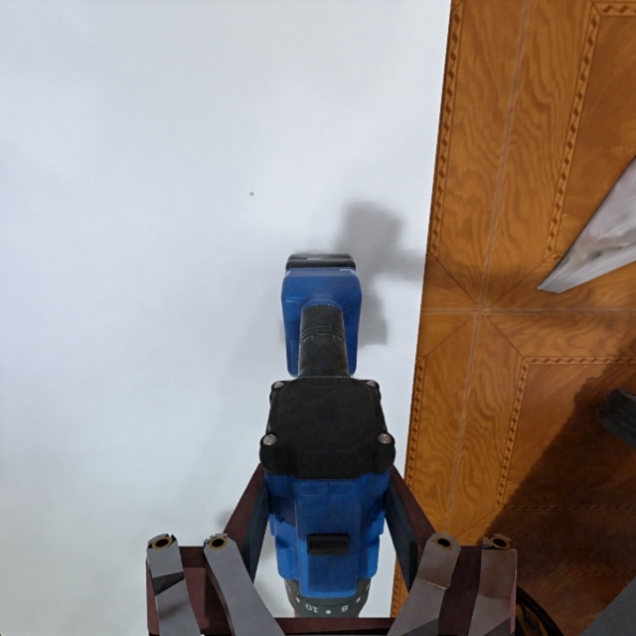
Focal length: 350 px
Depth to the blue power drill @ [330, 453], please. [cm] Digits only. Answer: 13.6
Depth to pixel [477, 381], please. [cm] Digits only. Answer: 49.2
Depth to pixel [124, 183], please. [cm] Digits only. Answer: 39.0
